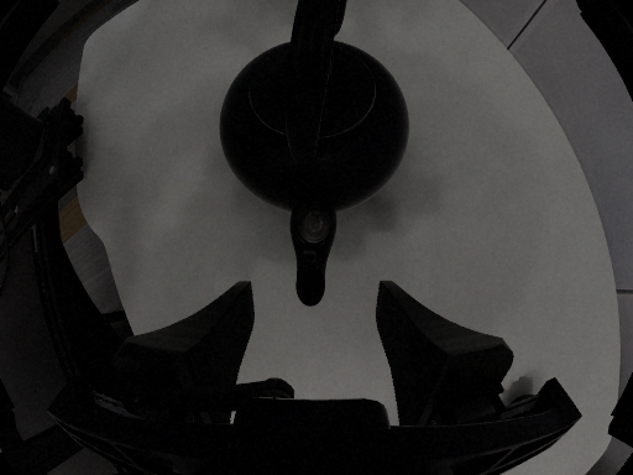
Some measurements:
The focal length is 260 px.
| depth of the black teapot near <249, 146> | 0.137 m |
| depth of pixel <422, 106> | 0.225 m |
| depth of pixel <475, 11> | 0.248 m |
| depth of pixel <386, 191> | 0.215 m |
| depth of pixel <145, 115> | 0.228 m |
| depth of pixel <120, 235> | 0.213 m |
